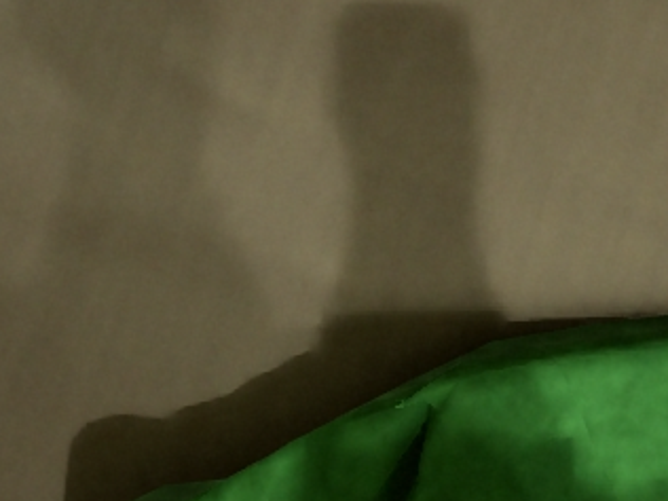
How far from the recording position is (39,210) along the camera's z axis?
155 millimetres

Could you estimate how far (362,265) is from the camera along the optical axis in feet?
0.462

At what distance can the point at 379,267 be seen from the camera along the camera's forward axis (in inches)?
5.51

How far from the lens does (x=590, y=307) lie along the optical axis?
5.14 inches

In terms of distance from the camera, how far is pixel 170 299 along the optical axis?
0.485ft

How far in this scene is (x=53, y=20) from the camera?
0.159 meters

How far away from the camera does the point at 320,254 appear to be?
0.143 m

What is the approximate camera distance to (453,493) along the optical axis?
10.3cm

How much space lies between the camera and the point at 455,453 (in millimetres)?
105
